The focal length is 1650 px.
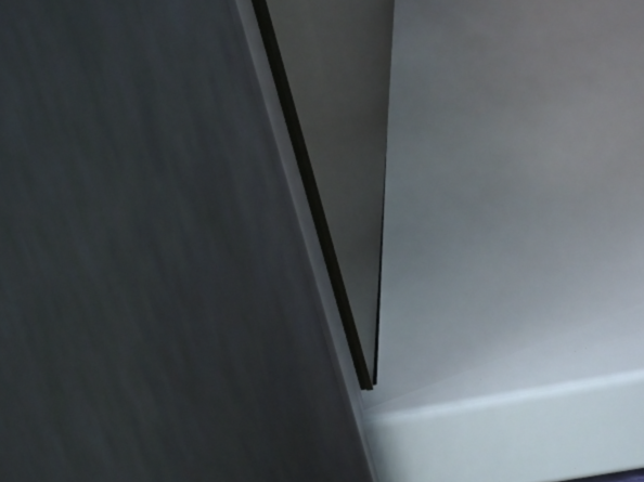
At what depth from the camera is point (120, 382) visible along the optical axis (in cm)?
34.2

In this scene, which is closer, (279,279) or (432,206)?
(279,279)

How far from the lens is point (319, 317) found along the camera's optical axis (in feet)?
1.088

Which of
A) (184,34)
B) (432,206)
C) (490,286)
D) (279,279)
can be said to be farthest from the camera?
(432,206)

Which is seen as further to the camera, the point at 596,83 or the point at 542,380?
the point at 596,83

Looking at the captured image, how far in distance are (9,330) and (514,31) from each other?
23.4 cm

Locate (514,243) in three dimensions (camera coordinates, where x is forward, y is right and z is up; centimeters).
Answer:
(40.4, 4.7, -0.1)

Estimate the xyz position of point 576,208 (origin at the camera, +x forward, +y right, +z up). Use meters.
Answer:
(0.412, 0.064, 0.008)

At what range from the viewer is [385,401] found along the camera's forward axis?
359 millimetres

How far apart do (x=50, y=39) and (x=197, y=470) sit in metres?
0.102

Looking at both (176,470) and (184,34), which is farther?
(176,470)

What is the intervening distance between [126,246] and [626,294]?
0.118 m

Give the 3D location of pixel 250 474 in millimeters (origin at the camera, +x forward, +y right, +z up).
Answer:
(352, -15, -50)

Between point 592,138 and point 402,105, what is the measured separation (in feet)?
0.226

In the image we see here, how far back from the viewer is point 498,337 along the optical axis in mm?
370

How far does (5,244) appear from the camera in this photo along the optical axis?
32.6 centimetres

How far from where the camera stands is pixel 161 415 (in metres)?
0.345

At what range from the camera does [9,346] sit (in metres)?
0.339

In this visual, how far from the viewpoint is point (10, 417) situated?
34.8 centimetres

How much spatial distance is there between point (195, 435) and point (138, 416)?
0.013 meters

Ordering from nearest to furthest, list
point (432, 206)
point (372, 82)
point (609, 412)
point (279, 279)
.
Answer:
point (279, 279)
point (609, 412)
point (432, 206)
point (372, 82)

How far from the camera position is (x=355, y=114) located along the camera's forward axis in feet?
1.364

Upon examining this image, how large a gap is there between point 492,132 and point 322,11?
86 millimetres
